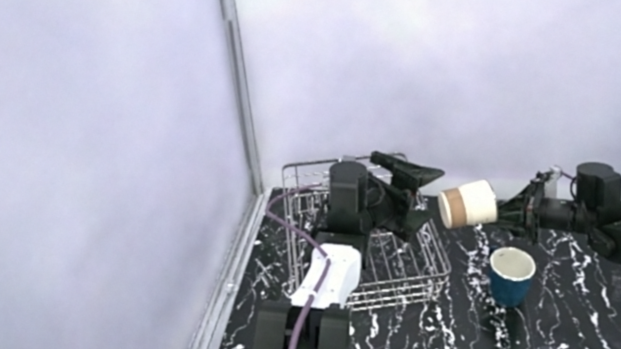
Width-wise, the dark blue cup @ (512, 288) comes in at 8.5 cm.
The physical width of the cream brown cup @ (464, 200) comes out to 7.0 cm.
